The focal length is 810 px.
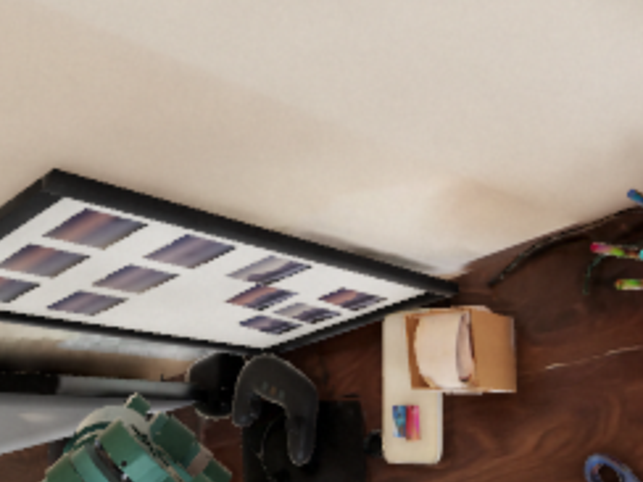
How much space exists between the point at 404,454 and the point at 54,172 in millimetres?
494

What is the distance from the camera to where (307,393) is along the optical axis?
98.9 centimetres

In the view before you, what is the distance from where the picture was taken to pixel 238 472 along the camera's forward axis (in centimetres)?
111.1

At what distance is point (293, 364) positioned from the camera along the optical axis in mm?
1069

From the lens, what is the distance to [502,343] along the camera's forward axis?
2.649 feet

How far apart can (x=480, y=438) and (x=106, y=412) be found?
38.3cm

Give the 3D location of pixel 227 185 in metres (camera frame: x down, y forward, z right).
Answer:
(-0.042, 0.645, -0.069)

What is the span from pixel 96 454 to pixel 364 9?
1.016 feet

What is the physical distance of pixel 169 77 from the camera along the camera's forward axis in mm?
497

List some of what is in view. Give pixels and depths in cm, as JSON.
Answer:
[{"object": "black game controller", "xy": [267, 375], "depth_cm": 103.5}, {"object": "framed photo collage", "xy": [56, 241], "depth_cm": 70.8}]

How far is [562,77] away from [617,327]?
0.316 meters

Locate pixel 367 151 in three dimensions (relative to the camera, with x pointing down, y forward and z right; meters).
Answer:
(-0.065, 0.604, 0.036)

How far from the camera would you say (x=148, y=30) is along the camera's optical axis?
1.485 feet

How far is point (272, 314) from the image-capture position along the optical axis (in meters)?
0.948

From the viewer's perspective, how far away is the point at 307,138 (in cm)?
57.9
